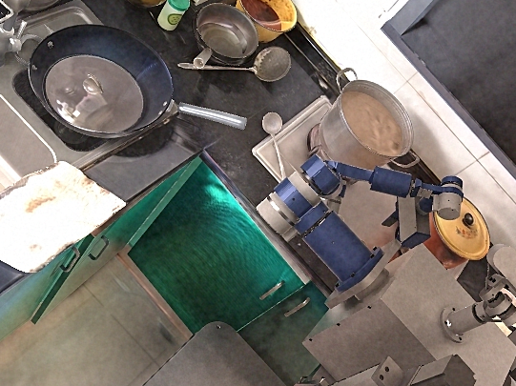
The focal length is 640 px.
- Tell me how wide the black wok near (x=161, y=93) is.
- 0.33 meters
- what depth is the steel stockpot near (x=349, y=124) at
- 1.82 meters
